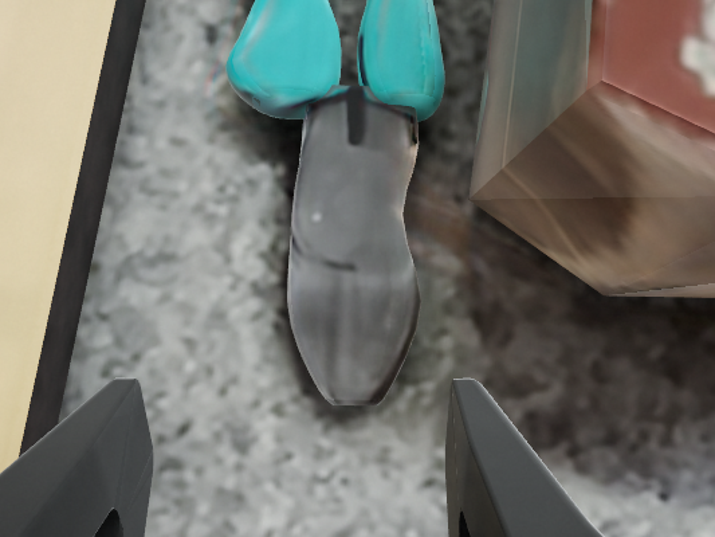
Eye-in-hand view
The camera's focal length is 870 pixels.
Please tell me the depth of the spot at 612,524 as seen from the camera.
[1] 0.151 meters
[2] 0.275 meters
[1] 0.151 meters
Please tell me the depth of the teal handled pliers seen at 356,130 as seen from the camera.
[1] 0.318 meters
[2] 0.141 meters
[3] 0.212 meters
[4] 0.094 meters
[2] 0.141 meters
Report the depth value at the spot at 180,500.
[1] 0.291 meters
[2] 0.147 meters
[2] 0.147 meters
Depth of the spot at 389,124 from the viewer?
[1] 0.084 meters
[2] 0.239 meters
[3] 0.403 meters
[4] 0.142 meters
[4] 0.142 meters
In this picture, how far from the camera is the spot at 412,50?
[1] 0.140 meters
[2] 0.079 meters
[1] 0.140 meters
